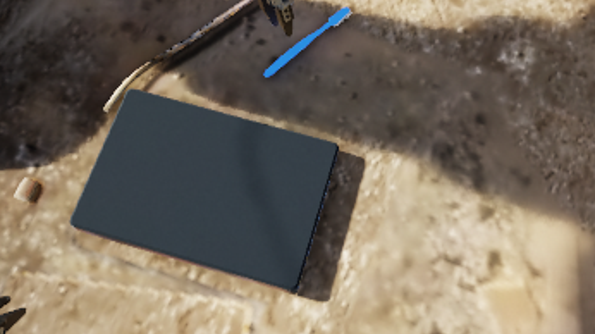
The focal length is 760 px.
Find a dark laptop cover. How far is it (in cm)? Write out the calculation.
Location: (172, 155)
Opposite edges: (98, 153), (317, 218)
Apparent span = √((317 - 98)² + (218 - 153)²) = 228 px
True span ≈ 31.1 cm
Depth = focal length · true span / apparent span = 760 · 31.1 / 228 = 103.7 cm
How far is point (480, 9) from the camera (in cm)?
117.8
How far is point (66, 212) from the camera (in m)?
1.029
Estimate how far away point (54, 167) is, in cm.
105.8
